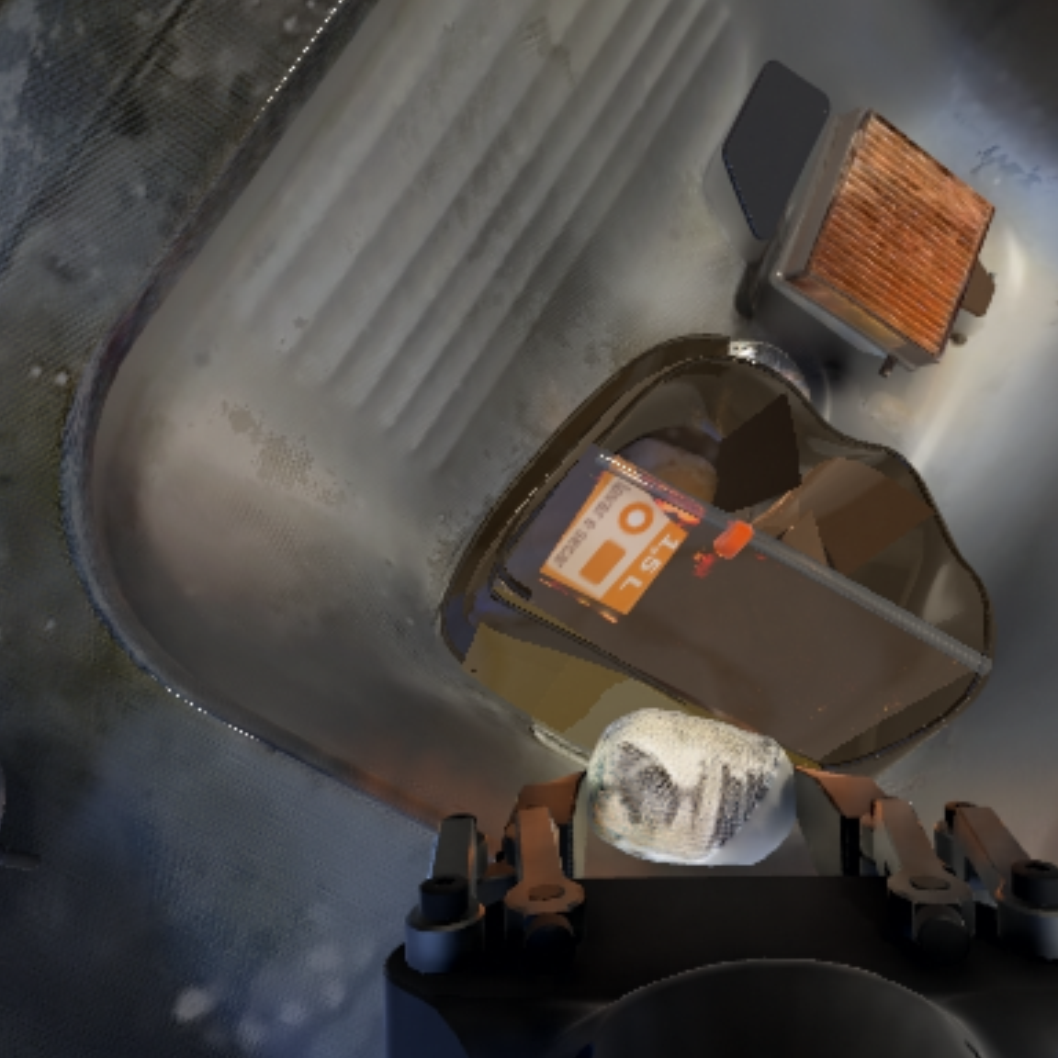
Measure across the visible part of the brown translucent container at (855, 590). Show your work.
Physical size: about 23.9 cm
Edges: (526, 464), (928, 738)
Apparent size = sqrt((928 - 526)^2 + (738 - 464)^2) = 486 px
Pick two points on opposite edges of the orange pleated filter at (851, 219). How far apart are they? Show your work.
Physical size: about 17.0 cm
Edges: (733, 122), (959, 308)
Apparent size = sqrt((959 - 733)^2 + (308 - 122)^2) = 293 px
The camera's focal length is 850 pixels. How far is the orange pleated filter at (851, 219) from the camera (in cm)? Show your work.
Distance = focal length * physical size / apparent size = 850 * 17.0 / 293 = 49.3 cm
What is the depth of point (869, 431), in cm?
54.0
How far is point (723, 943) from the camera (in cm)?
11.2
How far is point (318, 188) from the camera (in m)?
0.303
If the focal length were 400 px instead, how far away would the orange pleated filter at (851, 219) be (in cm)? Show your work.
Distance = focal length * physical size / apparent size = 400 * 17.0 / 293 = 23.2 cm
